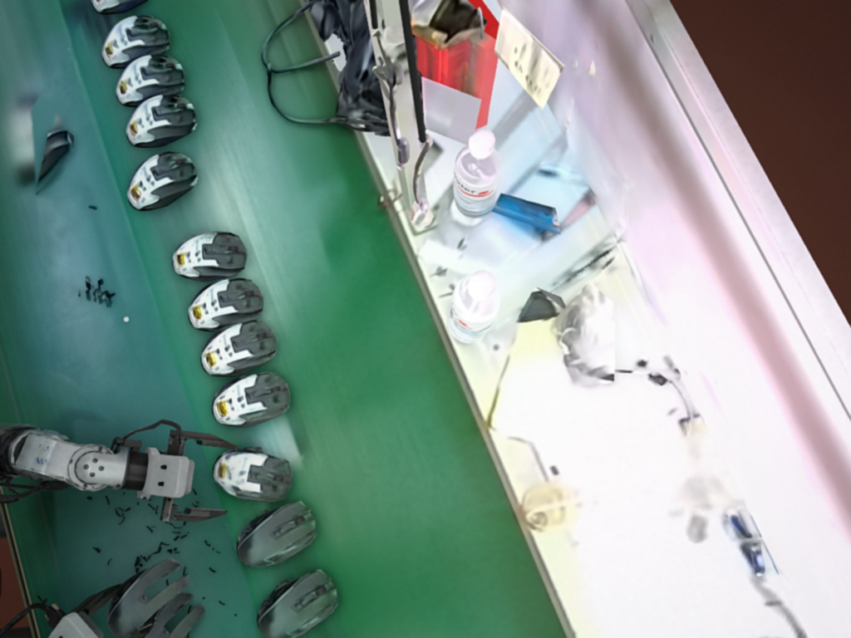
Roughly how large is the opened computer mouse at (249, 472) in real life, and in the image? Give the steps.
Real span ≈ 12.2 cm
Edge pixels: (212, 468), (292, 478)
Apparent span = √((292 - 212)² + (478 - 468)²) = 81 px
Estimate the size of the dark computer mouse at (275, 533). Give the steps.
Real span ≈ 11.7 cm
Edge pixels: (239, 557), (310, 512)
Apparent span = √((310 - 239)² + (557 - 512)²) = 84 px
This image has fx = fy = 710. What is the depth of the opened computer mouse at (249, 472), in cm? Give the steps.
Depth = focal length × real span / apparent span = 710 × 12.2 / 81 = 106.9 cm
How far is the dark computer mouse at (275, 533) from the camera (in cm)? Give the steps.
Depth = focal length × real span / apparent span = 710 × 11.7 / 84 = 98.9 cm
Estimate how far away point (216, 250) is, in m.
1.07
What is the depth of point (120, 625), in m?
0.91
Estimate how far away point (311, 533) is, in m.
1.00
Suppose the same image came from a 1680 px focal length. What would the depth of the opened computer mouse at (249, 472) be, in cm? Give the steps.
Depth = focal length × real span / apparent span = 1680 × 12.2 / 81 = 253.0 cm
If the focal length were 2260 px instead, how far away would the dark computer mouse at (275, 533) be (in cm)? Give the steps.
Depth = focal length × real span / apparent span = 2260 × 11.7 / 84 = 314.8 cm
